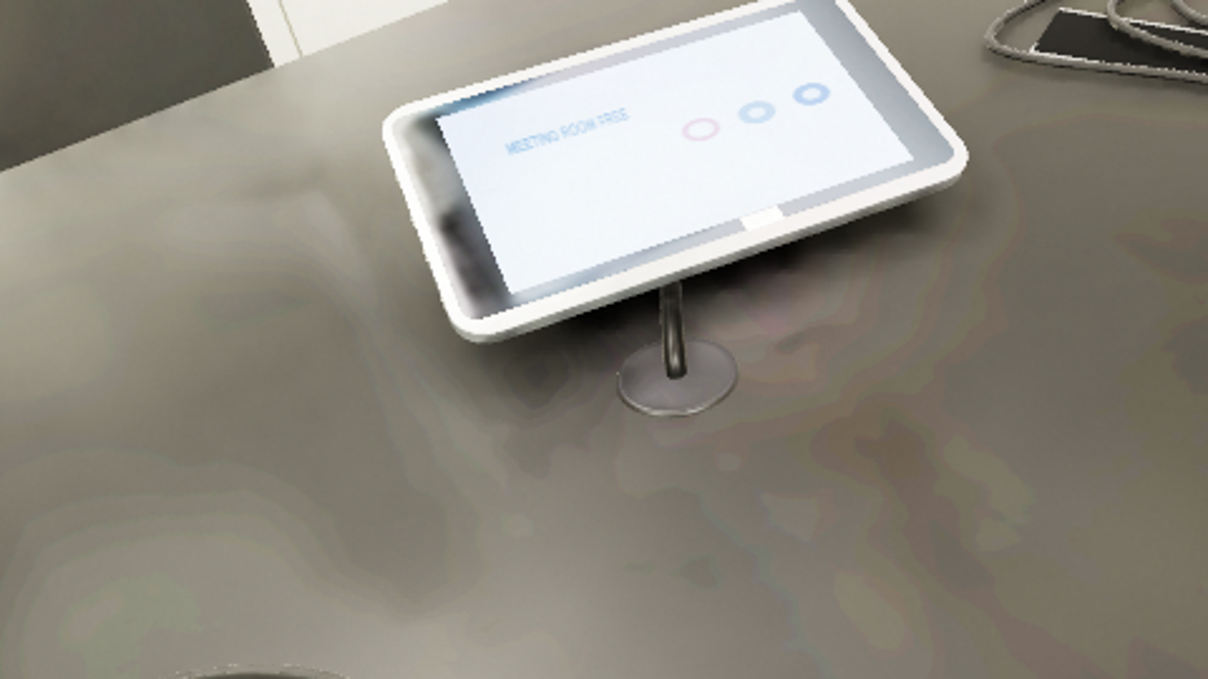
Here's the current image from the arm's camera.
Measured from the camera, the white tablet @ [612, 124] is 48.0 centimetres away.
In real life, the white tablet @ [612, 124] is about 26.7 centimetres long.
